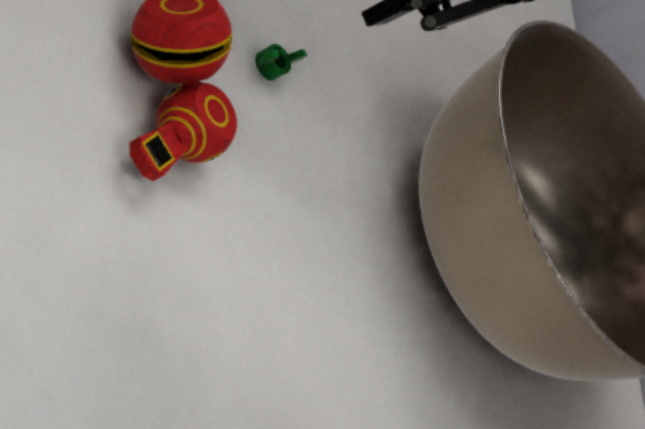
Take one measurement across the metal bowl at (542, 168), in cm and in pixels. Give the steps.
Physical size: about 19.2 cm
Edge pixels: (483, 64), (640, 377)
Size in the image = sqrt((640 - 483)^2 + (377 - 64)^2) = 350 px
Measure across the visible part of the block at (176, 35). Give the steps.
Physical size: about 5.0 cm
Edge pixels: (138, 60), (223, 7)
Size in the image = sqrt((223 - 138)^2 + (60 - 7)^2) = 100 px
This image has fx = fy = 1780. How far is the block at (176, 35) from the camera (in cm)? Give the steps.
Distance = focal length * physical size / size in the image = 1780 * 5.0 / 100 = 89.0 cm
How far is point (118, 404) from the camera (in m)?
0.792
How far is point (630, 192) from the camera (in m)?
1.119
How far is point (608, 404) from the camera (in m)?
1.119
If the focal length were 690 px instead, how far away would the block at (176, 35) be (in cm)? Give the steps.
Distance = focal length * physical size / size in the image = 690 * 5.0 / 100 = 34.5 cm
